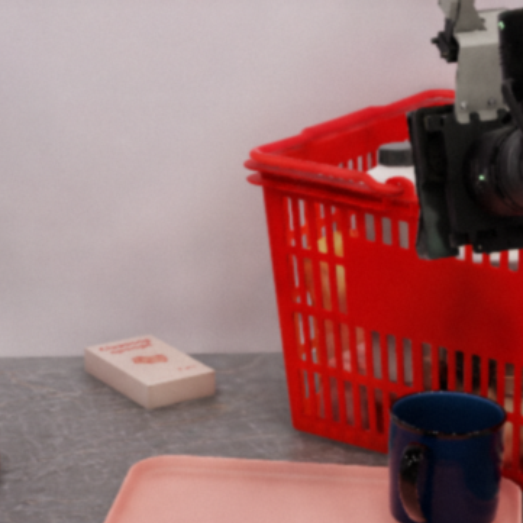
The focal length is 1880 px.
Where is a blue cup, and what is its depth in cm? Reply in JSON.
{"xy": [438, 497], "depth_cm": 138.5}
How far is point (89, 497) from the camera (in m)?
1.454
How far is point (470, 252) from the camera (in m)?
1.429
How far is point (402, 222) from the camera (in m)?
1.482
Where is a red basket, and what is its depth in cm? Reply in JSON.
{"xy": [404, 284], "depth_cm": 147.4}
